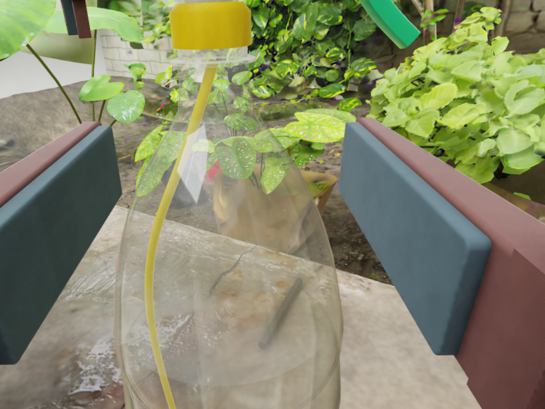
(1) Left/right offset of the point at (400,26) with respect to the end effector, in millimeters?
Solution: 57 mm to the right
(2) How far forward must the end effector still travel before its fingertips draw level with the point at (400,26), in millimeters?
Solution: 38 mm
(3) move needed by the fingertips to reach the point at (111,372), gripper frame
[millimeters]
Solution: 141 mm to the left, 331 mm down, 212 mm forward
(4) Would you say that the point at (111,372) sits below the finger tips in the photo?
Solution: Yes
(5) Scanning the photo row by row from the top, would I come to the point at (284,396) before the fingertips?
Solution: No
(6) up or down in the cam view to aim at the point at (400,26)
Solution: Up
